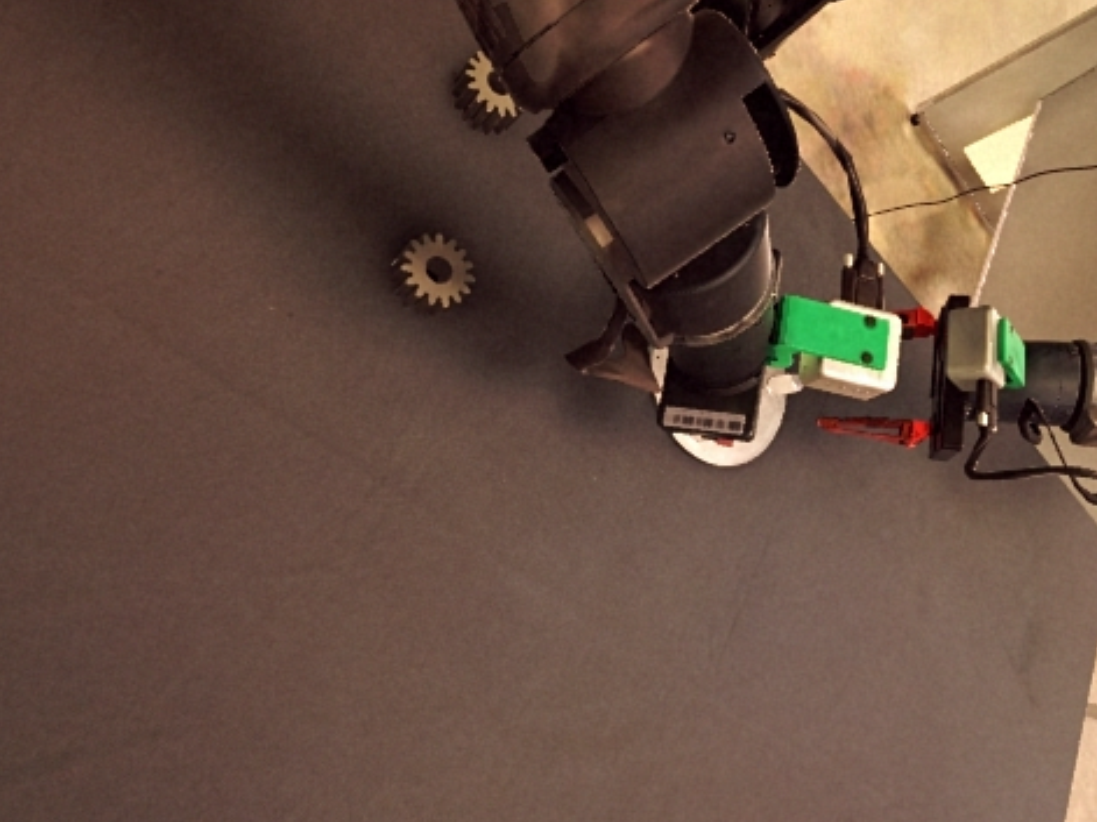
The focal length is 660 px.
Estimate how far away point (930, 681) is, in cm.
62.6
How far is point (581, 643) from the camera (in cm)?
42.9
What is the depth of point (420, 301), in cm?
38.2
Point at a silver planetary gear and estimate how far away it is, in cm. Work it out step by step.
Pixel: (413, 275)
Opposite edges: (405, 249), (458, 302)
Size in the image = √((458 - 405)² + (302 - 249)²) = 75 px
Actual size ≈ 4.0 cm
Depth = focal length × actual size / size in the image = 660 × 4.0 / 75 = 35.2 cm
